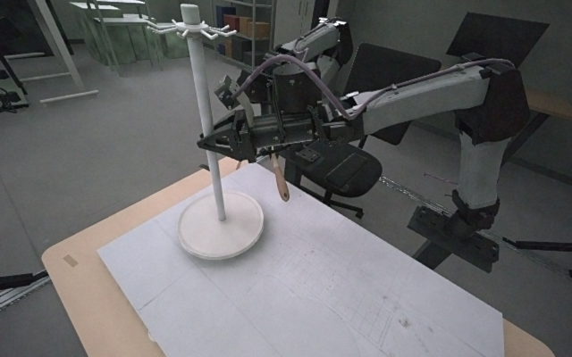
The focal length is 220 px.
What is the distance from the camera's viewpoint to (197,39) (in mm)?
297

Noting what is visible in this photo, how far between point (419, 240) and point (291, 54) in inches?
58.52

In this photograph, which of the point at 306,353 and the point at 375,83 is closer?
the point at 306,353

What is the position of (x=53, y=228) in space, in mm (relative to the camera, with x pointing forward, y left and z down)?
(1262, 1321, 287)

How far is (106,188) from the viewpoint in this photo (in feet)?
5.018

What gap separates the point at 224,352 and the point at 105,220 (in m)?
0.475

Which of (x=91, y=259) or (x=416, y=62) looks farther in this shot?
(x=416, y=62)

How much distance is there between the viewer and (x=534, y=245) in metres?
1.444

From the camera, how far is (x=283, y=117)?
1.240 ft

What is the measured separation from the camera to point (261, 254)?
0.550 m

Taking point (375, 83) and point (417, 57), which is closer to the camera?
point (417, 57)

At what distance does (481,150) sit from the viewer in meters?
0.399

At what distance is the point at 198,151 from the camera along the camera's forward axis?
197.5 centimetres

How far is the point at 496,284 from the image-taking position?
4.327ft

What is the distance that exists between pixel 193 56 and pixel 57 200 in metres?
1.748

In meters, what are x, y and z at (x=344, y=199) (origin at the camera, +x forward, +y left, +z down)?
(1.721, -0.453, 0.162)

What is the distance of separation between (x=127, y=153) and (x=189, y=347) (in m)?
1.910
